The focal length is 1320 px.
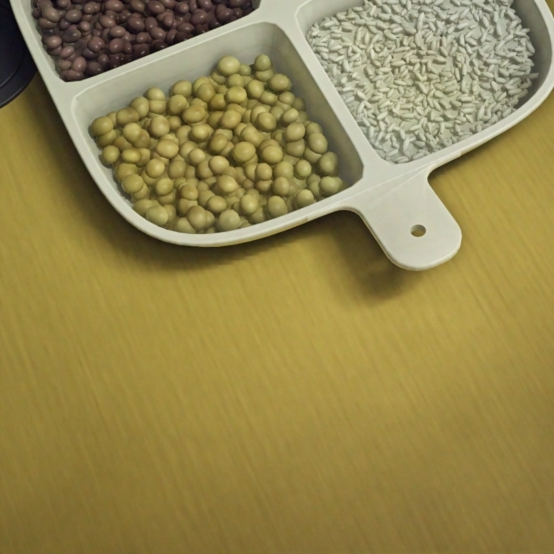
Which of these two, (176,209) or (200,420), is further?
(176,209)

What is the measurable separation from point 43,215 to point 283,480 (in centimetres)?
12.1

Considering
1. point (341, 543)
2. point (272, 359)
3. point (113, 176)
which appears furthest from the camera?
point (113, 176)

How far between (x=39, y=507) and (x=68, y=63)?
0.495ft

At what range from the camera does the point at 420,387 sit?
1.292 feet

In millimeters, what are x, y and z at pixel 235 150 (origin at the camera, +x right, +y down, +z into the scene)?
(-13, -41, 420)

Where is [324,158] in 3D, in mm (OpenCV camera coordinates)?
(15, -38, 419)

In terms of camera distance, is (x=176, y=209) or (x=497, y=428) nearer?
(x=497, y=428)

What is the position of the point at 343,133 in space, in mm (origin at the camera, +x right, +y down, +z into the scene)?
(21, -45, 417)

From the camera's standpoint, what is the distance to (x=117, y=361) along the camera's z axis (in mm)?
403

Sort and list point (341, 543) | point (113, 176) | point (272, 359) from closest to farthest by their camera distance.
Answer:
point (341, 543), point (272, 359), point (113, 176)

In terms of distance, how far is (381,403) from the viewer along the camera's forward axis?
0.39 metres

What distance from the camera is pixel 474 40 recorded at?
441 millimetres

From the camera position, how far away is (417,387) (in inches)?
15.50

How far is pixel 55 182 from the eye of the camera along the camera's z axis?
1.428 feet

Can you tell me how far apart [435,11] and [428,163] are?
0.224 ft

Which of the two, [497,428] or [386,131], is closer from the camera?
[497,428]

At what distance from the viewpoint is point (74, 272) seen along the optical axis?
16.47 inches

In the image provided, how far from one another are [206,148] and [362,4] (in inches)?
3.02

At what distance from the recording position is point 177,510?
379mm

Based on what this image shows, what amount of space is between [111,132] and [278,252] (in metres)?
0.07

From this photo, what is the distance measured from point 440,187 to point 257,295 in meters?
0.07

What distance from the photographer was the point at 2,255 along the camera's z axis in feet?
1.39
